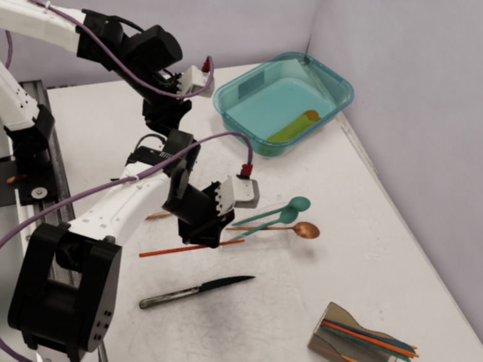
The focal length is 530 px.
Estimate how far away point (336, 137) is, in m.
1.425
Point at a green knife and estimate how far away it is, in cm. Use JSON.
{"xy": [382, 349], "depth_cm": 99.2}
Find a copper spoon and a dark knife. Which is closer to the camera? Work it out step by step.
Copper spoon: at (309, 230), depth ≈ 111.2 cm
Dark knife: at (382, 339), depth ≈ 100.4 cm
Depths: 100.4 < 111.2
Closer: dark knife
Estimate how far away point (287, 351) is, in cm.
101.2
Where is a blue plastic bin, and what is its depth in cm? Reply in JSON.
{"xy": [263, 101], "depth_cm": 145.3}
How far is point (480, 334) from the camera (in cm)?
112.9
